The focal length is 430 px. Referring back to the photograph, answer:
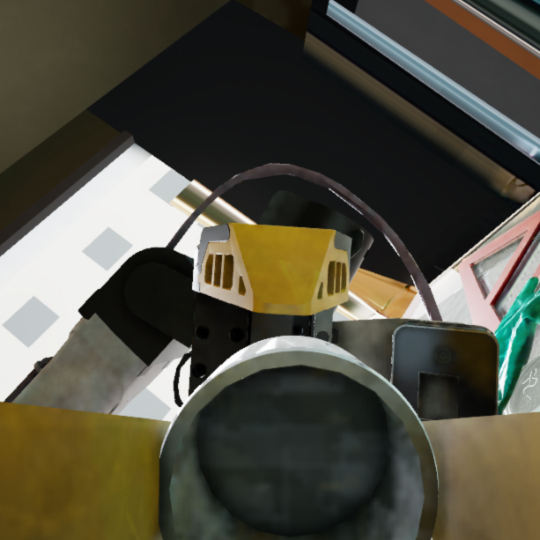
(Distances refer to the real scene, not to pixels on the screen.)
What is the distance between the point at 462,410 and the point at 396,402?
0.404ft

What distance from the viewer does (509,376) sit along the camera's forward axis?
0.655m

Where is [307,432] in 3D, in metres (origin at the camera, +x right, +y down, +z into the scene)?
(0.008, 0.034, 0.091)

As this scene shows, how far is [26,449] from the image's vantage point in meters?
0.037

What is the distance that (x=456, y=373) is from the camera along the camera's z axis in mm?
175

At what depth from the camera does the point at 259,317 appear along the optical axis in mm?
194

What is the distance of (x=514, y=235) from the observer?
1.143 meters

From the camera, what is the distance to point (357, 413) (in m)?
0.091

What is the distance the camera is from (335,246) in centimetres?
14.2

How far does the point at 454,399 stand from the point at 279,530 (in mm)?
121

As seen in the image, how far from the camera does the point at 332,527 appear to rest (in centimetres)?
9.2

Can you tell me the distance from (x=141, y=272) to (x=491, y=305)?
0.919 meters

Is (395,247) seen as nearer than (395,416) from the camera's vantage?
No

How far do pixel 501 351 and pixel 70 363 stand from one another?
699 millimetres

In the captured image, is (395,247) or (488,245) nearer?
(395,247)

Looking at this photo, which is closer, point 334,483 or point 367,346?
point 334,483

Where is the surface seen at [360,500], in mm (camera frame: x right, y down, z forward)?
(19, 48, 91)
